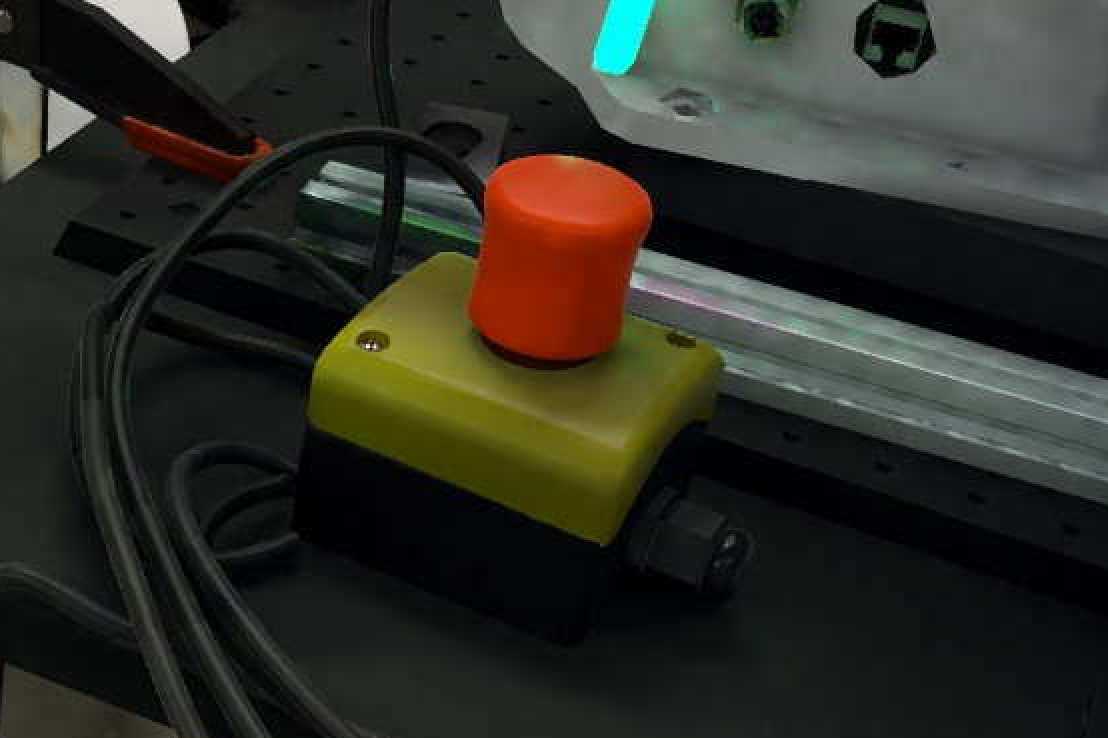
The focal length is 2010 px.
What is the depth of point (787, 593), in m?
0.509
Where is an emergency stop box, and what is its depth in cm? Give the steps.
Location: (435, 491)
Opposite edges: (312, 379), (751, 536)
Size in pixels = √((751 - 312)² + (536 - 379)²) = 466 px
Actual size ≈ 11.2 cm
Distance from the camera = focal length × actual size / size in pixels = 2010 × 11.2 / 466 = 48.3 cm
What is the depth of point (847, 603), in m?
0.509
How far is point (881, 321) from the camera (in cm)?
55.7
